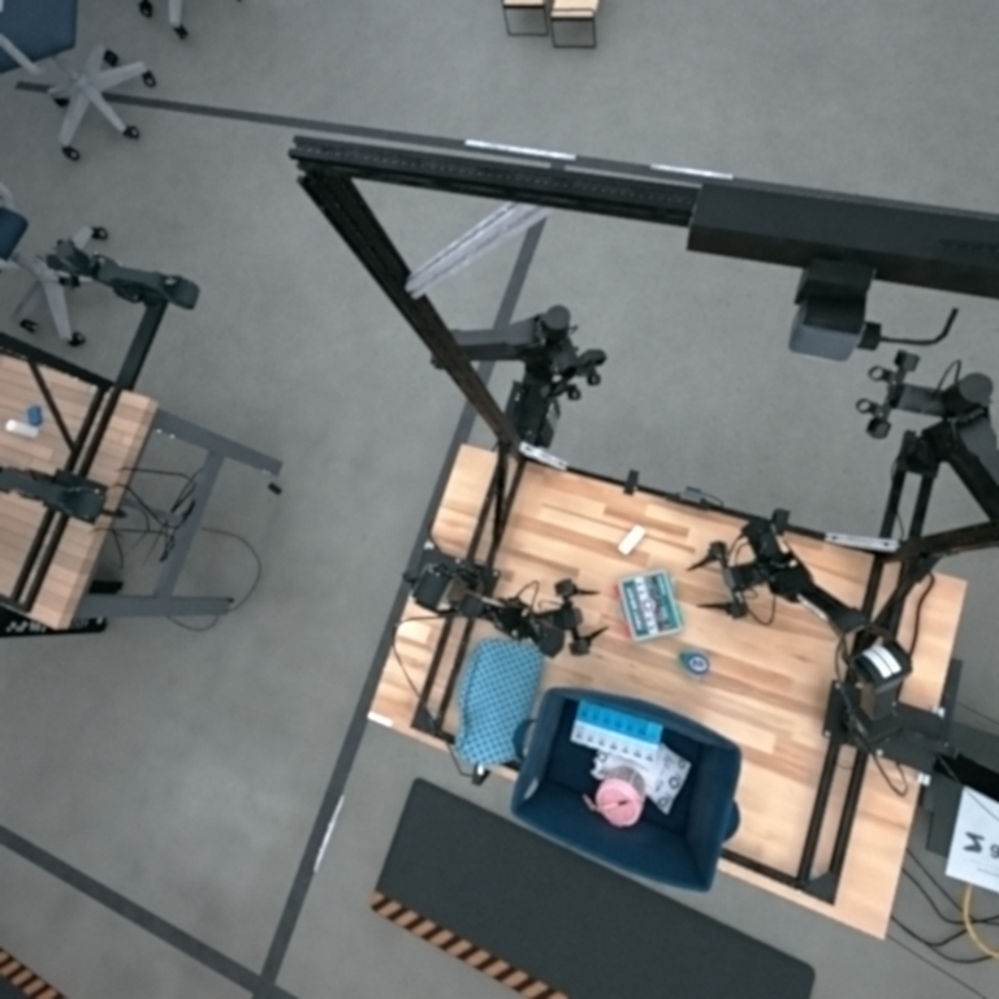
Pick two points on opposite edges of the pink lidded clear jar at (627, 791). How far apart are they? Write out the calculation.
Physical size ~ 11.2 cm
Edges: (603, 813), (642, 778)
Size in pixels = sqrt((642 - 603)**2 + (813 - 778)**2) = 52 px
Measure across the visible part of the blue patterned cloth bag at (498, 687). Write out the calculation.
Physical size ~ 30.6 cm
Edges: (478, 769), (510, 641)
Size in pixels = sqrt((510 - 478)**2 + (769 - 641)**2) = 132 px
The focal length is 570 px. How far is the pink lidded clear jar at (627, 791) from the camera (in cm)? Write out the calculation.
Distance from the camera = focal length * physical size / size in pixels = 570 * 11.2 / 52 = 122.8 cm
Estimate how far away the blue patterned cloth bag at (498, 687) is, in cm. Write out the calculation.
Distance from the camera = focal length * physical size / size in pixels = 570 * 30.6 / 132 = 132.1 cm
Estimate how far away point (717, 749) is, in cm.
118.1
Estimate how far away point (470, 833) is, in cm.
215.5
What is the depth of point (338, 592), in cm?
245.7
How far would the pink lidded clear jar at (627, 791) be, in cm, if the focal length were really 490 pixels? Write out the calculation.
Distance from the camera = focal length * physical size / size in pixels = 490 * 11.2 / 52 = 105.5 cm
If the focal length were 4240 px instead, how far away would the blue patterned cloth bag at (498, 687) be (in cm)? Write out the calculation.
Distance from the camera = focal length * physical size / size in pixels = 4240 * 30.6 / 132 = 982.9 cm
